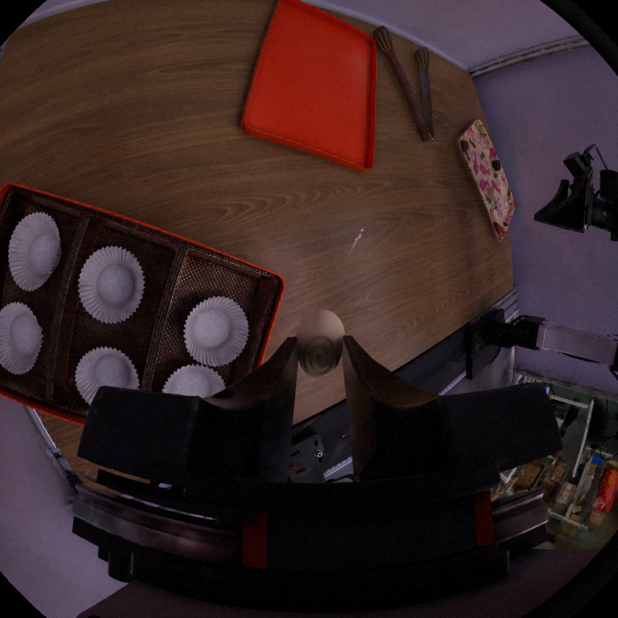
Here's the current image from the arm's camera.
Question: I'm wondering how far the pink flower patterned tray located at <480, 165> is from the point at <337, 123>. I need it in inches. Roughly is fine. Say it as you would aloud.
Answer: Eighteen inches

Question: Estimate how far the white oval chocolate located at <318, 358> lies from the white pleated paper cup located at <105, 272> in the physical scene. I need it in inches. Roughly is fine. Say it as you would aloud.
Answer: Ten inches

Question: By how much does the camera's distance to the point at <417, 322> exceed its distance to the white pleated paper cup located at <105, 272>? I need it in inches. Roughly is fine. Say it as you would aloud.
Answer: Nine inches

